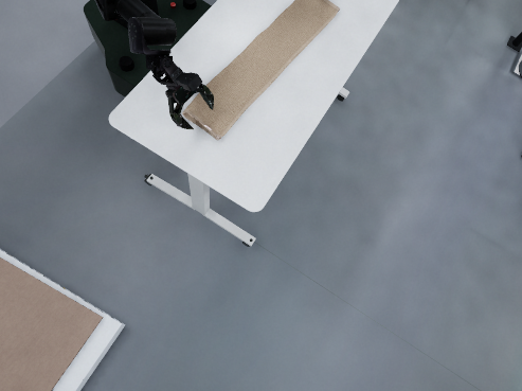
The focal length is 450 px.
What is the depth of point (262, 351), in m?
2.033
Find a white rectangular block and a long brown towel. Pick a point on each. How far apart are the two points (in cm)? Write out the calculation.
White rectangular block: pixel (99, 340), depth ≈ 183.3 cm
Long brown towel: pixel (310, 13), depth ≈ 181.9 cm
Gap across the image ≈ 159.4 cm
Depth gap = 183.3 − 181.9 = 1.4 cm
Distance = √(gap across the image² + depth gap²) = √(159.4² + 1.4²) = 159.4 cm
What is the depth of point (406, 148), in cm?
260.8
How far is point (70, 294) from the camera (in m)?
1.876
